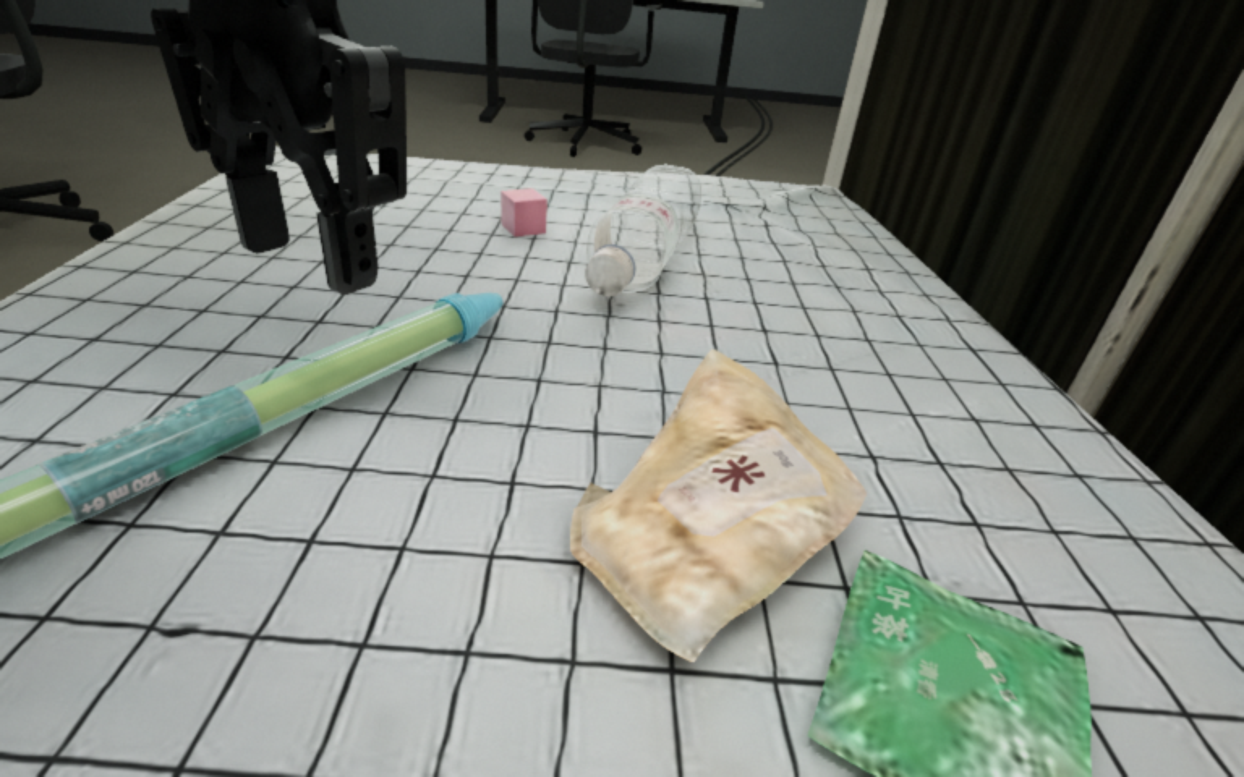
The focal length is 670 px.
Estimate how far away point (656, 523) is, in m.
0.272
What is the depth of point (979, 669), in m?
0.247
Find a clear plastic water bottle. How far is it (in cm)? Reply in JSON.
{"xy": [643, 229], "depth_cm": 48.9}
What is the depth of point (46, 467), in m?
0.265
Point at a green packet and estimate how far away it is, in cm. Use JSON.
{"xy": [946, 696], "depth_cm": 23.6}
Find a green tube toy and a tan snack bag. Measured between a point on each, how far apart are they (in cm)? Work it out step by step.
Green tube toy: pixel (326, 376), depth ~ 34.7 cm
Tan snack bag: pixel (737, 467), depth ~ 29.0 cm
Gap across the image ~ 20.8 cm
Depth gap = 34.7 - 29.0 = 5.7 cm
Total distance = sqrt(gap across the image**2 + depth gap**2) = sqrt(20.8**2 + 5.7**2) = 21.6 cm
